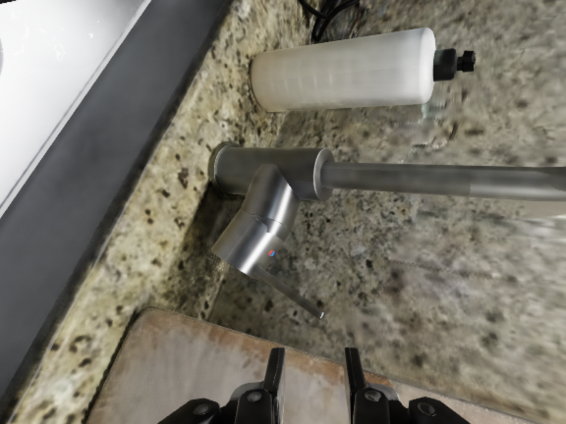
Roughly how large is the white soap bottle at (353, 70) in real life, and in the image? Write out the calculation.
True span ≈ 17.5 cm
Endpoints: (249, 80), (433, 64)
Apparent span = √((433 - 249)² + (80 - 64)²) = 185 px
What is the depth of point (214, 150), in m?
0.288
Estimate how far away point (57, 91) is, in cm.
30.2
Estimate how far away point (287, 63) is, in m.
0.299
